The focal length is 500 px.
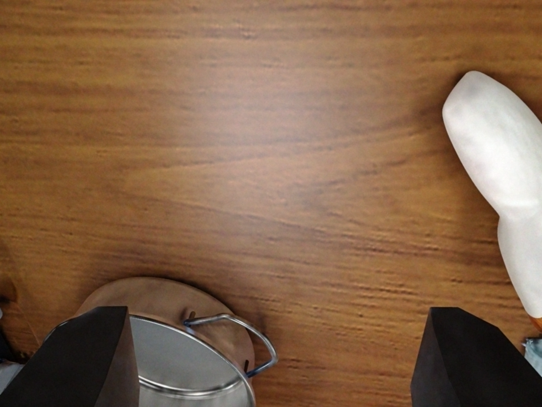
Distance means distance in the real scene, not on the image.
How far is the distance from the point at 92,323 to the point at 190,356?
0.18 m

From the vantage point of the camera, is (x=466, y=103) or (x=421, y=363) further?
(x=466, y=103)

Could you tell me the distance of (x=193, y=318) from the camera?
20.1cm

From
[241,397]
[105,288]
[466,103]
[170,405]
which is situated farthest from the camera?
[170,405]

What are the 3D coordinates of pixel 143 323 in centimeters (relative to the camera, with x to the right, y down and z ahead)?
(-6.3, 5.9, 24.5)

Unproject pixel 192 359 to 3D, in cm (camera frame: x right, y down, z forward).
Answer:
(-4.0, 8.0, 25.5)

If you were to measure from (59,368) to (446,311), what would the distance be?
6.4 cm

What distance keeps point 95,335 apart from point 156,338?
0.18m

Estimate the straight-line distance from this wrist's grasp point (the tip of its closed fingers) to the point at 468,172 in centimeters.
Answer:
8.9

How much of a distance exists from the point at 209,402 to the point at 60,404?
0.21 m

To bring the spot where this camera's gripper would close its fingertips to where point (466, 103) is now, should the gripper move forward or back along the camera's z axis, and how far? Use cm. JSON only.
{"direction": "forward", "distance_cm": 4.2}

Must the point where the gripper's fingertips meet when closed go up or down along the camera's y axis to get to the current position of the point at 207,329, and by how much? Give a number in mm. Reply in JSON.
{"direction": "down", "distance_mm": 24}

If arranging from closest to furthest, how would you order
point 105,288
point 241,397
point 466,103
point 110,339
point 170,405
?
1. point 110,339
2. point 466,103
3. point 105,288
4. point 241,397
5. point 170,405

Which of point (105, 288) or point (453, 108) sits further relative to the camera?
point (105, 288)

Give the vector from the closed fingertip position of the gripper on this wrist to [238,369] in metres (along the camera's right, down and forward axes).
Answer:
(-0.015, 0.040, 0.110)

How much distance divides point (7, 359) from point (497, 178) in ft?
0.87

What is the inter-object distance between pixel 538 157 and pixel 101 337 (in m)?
0.12

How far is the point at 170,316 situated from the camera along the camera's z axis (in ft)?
0.67

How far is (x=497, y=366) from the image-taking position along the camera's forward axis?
7.6 cm

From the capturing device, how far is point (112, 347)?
0.08 metres

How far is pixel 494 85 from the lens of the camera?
5.51 inches

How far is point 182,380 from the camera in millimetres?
268

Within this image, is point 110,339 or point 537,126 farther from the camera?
point 537,126

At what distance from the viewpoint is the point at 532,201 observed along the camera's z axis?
14.5cm

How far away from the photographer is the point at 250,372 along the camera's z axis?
8.45 inches

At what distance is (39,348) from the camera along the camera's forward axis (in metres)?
0.08

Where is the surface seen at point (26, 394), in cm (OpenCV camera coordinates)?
(-3.5, 2.7, 7.2)
